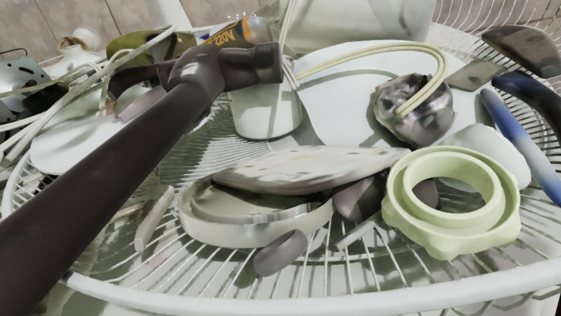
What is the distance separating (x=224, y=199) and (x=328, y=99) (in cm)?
11.7

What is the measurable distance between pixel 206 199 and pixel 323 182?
73 millimetres

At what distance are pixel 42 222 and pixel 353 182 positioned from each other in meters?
0.13

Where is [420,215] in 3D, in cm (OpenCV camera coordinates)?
(5.5, 2.3, 12.7)

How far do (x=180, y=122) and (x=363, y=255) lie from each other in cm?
11.1

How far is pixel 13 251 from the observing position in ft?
0.27

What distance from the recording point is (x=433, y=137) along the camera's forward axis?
188 mm

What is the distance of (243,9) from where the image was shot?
85.3 centimetres

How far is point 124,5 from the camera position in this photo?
2.924 ft

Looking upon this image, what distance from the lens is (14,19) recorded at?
0.95 metres

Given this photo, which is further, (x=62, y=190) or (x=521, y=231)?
(x=521, y=231)

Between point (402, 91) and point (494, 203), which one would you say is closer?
point (494, 203)

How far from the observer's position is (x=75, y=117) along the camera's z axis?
25.8cm

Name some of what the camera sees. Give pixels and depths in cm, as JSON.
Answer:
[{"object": "speckled flat slab", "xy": [330, 164], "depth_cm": 17.4}, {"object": "pale green plastic ring", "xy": [478, 166], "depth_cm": 13.2}]

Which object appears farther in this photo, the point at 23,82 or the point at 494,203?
the point at 23,82

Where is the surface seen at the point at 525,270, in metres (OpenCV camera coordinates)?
(0.049, 0.023, 0.065)

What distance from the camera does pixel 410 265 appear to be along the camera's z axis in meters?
0.16

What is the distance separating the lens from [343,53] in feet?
0.91
